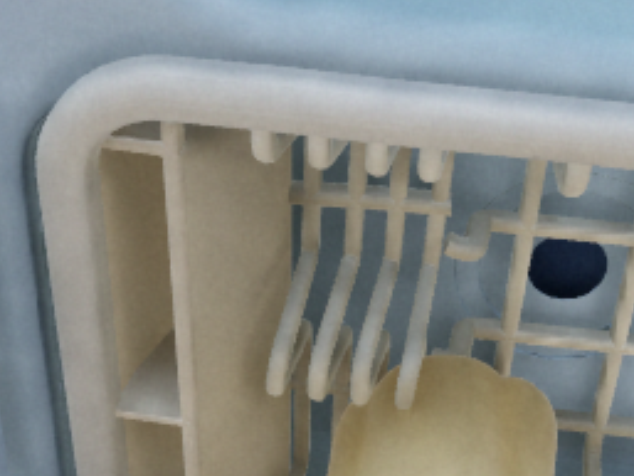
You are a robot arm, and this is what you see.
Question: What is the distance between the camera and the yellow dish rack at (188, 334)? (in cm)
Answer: roughly 17.1 centimeters

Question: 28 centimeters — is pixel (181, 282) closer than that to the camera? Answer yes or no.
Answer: yes

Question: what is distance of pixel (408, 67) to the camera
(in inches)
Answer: roughly 5.7 inches

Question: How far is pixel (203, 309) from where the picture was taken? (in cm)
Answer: roughly 17.4 centimeters

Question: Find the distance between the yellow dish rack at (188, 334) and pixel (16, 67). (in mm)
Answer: roughly 50 millimeters

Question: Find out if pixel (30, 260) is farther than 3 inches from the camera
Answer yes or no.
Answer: yes

